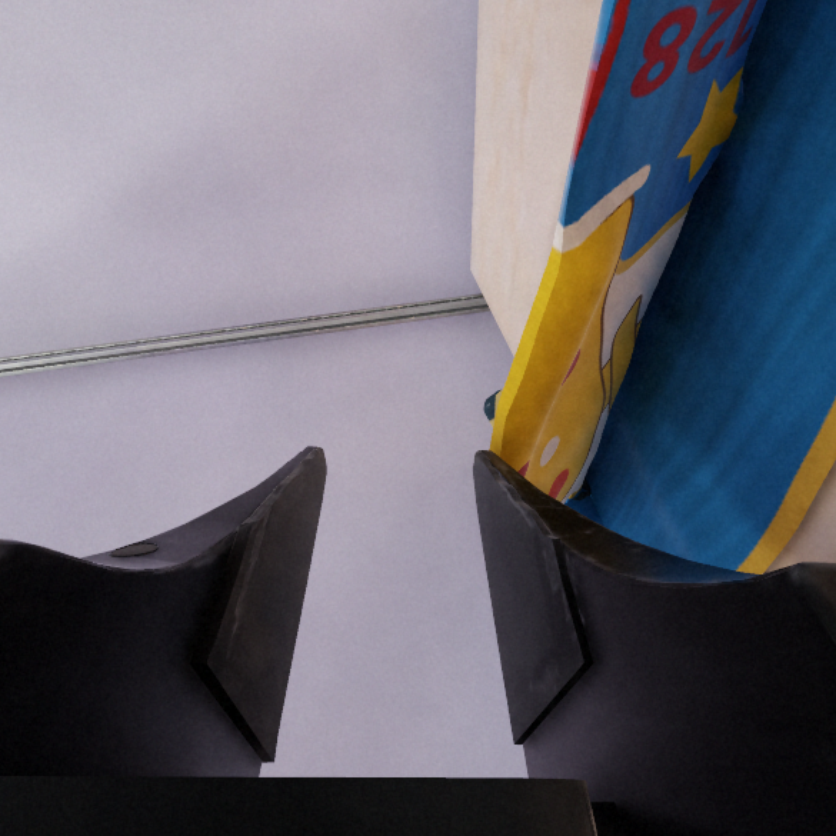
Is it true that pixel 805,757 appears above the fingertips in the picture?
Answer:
no
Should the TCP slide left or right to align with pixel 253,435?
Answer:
left
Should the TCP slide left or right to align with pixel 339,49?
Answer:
left
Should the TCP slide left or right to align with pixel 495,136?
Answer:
right
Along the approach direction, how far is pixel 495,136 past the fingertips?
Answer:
334 millimetres
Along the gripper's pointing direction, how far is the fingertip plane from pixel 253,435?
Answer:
196 millimetres
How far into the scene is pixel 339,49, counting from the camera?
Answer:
421 millimetres
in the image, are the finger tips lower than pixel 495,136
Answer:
yes
